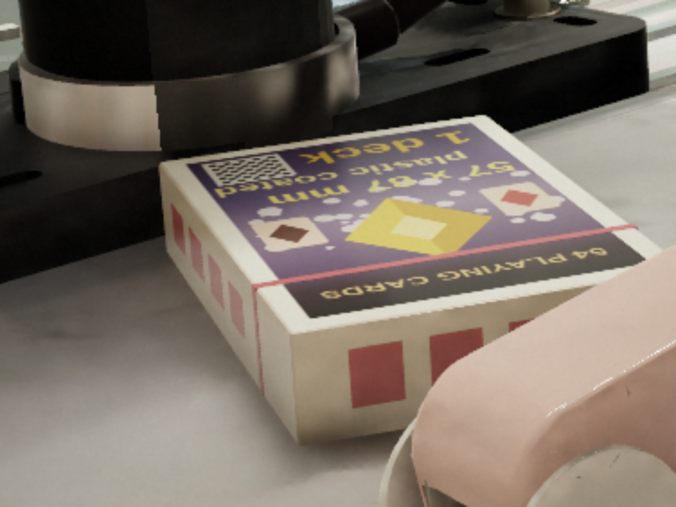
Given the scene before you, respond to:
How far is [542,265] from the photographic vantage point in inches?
14.13

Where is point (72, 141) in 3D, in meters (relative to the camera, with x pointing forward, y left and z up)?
(0.461, 0.050, 0.021)

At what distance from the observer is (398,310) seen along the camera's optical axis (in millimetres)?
345

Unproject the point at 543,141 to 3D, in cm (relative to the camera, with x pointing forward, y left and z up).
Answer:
(47.6, -4.0, 2.2)

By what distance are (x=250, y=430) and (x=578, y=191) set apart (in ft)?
0.241

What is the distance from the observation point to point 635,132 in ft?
1.569

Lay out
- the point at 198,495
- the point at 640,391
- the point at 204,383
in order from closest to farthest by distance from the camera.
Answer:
1. the point at 640,391
2. the point at 198,495
3. the point at 204,383

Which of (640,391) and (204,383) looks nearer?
(640,391)

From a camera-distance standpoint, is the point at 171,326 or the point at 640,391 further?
the point at 171,326

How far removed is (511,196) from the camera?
390mm

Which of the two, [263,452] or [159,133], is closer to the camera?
[263,452]

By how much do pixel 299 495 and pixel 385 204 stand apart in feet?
0.245

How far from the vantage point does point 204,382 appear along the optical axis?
0.369 meters

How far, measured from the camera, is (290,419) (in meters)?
0.348

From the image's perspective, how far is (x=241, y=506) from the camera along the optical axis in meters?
0.328

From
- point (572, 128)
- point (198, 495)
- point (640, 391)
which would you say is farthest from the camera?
point (572, 128)

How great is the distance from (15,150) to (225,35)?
0.046m

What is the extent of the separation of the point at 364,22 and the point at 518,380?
0.744 feet

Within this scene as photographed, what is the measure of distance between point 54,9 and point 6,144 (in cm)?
2.8

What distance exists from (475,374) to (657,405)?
0.021 meters

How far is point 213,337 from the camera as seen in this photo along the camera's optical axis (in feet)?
1.268

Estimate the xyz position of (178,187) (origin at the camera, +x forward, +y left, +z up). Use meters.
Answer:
(0.407, 0.027, 0.011)

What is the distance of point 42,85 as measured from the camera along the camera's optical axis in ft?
1.518
